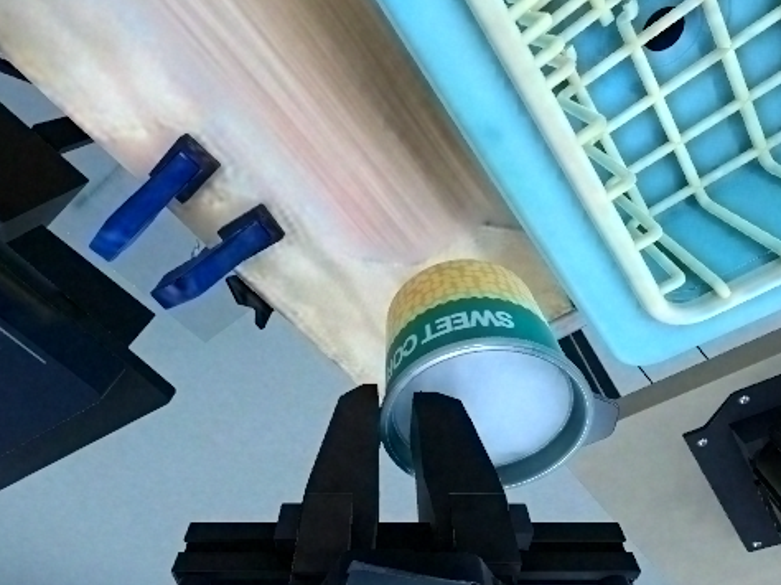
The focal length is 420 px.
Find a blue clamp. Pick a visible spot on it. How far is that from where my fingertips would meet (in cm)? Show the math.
Where the fingertips would meet: at (395, 411), depth ≈ 13.3 cm
Blue clamp: at (175, 165), depth ≈ 22.1 cm
Forward = object depth - fingertip depth = 22.1 - 13.3 = 8.8 cm
Right of the fingertips ≈ -11.4 cm
Down from the fingertips ≈ -10.1 cm
Total distance = sqrt(forward^2 + right^2 + down^2) = sqrt(8.8^2 + (-11.4)^2 + (-10.1)^2) = 17.6 cm
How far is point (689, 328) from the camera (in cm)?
18.4
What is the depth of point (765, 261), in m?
0.168
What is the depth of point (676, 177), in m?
0.204
